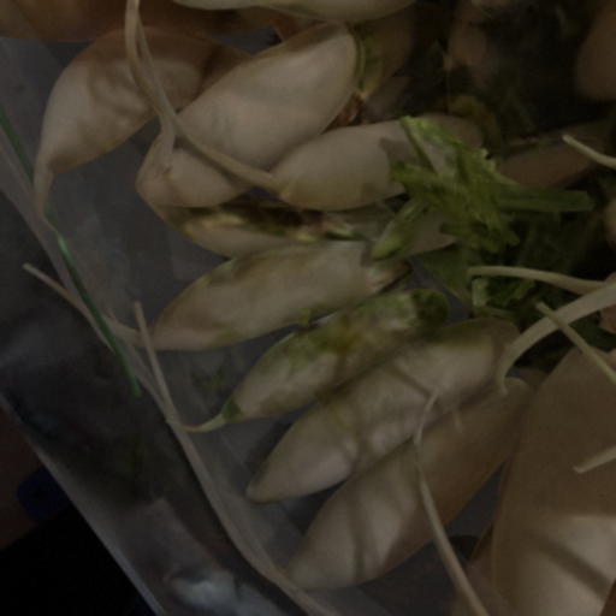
Which is the far one, the surface at column 552, row 550 or the surface at column 388, row 190? surface at column 388, row 190
The surface at column 438, row 157 and the white radish @ column 351, row 178: distance, in mm? 69
Checking: how far is the white radish @ column 351, row 178 from my camera right now, in mm? 239
What is the distance between the camera and the surface at column 347, row 89, in mm? 253
